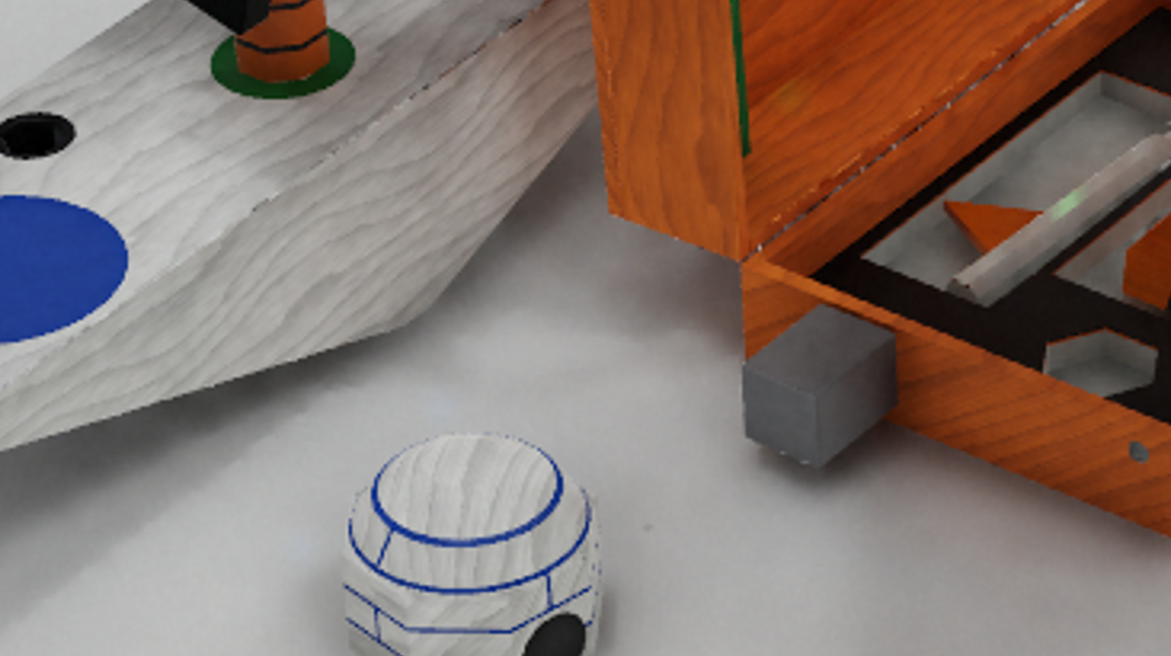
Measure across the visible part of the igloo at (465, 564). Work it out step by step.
Actual span ≈ 4.0 cm
Opposite edges: (343, 564), (600, 564)
Span in pixels = 600 - 343 = 257 px
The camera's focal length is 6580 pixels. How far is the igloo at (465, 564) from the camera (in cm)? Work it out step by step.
Depth = focal length · actual span / span in pixels = 6580 · 4.0 / 257 = 102.4 cm
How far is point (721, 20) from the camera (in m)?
1.04
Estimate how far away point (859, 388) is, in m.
1.05
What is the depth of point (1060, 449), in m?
1.04
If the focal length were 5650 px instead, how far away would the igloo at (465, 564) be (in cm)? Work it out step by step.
Depth = focal length · actual span / span in pixels = 5650 · 4.0 / 257 = 87.9 cm
